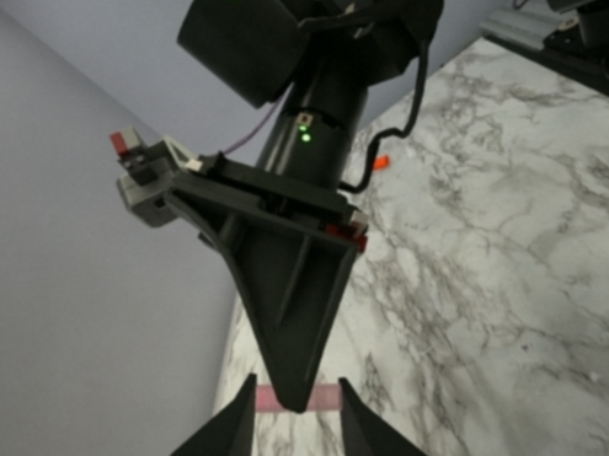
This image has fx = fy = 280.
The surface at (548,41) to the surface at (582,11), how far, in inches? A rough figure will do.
Straight line: 4 in.
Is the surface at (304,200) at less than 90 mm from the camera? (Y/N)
N.
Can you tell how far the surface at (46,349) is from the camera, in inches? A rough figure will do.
I'd estimate 15 in.
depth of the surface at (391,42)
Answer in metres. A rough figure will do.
That's 0.17 m.
